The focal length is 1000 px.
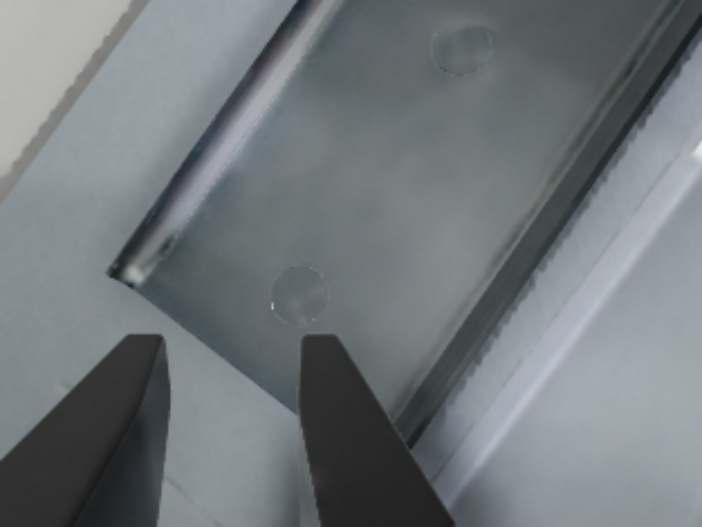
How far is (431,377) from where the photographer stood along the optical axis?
0.602 feet

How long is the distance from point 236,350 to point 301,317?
0.01 metres

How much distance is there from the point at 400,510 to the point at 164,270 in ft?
0.41

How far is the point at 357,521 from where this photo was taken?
3.20 inches

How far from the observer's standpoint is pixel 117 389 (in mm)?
99

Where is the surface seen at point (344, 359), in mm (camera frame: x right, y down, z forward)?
(-1, 10, 105)

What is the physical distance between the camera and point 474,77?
0.629ft

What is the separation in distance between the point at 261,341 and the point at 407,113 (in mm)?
52

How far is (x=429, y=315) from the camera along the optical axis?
186 millimetres

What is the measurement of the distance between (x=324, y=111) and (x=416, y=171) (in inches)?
0.89

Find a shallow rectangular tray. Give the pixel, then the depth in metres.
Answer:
(467,3), 0.194 metres

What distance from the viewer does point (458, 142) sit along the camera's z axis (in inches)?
7.49

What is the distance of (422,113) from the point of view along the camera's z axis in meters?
0.19

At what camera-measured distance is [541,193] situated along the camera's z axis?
186 mm

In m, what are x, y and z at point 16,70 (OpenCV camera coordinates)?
(-0.068, -0.039, 0.201)
